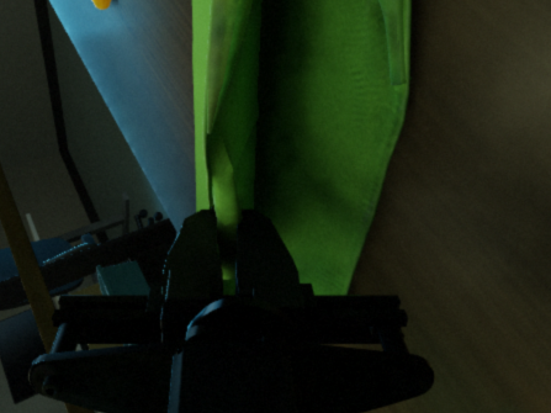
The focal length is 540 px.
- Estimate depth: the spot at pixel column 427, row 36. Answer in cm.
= 15.5
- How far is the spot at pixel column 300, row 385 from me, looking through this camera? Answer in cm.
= 14.0
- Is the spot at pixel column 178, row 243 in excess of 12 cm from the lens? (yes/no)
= Yes
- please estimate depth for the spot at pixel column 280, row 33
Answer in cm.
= 21.2
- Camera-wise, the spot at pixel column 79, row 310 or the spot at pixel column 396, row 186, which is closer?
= spot at pixel column 79, row 310
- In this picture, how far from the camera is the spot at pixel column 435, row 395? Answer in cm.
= 21.4
